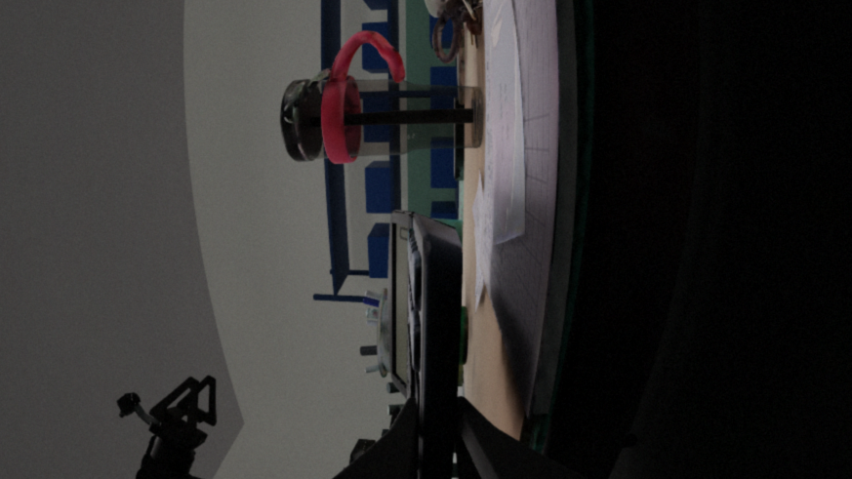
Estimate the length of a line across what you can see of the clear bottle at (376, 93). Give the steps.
Real size: about 15.3 cm
Edges: (297, 103), (449, 85)
Size in pixels = sqrt((449 - 297)^2 + (103 - 85)^2) = 153 px
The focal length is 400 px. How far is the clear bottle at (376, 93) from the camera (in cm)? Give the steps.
Depth = focal length * real size / size in pixels = 400 * 15.3 / 153 = 40.0 cm
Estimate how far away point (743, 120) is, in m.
0.787
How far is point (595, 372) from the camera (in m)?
0.143
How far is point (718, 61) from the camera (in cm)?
85.8
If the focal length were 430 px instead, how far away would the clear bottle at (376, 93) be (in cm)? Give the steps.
Depth = focal length * real size / size in pixels = 430 * 15.3 / 153 = 43.0 cm
